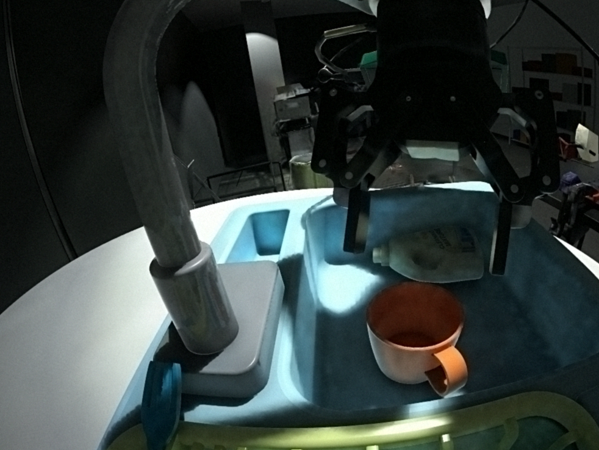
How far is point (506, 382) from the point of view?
0.476 feet

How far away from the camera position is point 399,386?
166 millimetres

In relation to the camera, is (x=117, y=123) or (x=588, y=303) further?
(x=588, y=303)

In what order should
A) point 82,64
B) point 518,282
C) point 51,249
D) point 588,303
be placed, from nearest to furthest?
point 588,303, point 518,282, point 51,249, point 82,64

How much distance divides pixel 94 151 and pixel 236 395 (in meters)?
1.489

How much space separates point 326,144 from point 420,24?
91mm

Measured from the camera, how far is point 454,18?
12.7 cm

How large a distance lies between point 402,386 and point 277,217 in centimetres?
18.4

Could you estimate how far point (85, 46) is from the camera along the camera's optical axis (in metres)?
1.106

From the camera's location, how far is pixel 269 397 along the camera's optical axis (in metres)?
0.111

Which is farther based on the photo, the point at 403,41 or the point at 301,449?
the point at 403,41

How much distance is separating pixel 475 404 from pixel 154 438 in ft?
0.394

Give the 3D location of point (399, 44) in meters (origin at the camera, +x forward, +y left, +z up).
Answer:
(0.144, -0.055, 0.098)

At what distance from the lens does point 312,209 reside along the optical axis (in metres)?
0.275

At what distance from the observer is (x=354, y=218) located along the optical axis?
0.177 m

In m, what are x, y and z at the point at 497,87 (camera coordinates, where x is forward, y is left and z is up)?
(0.136, -0.109, 0.076)

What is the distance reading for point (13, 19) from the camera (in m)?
0.574
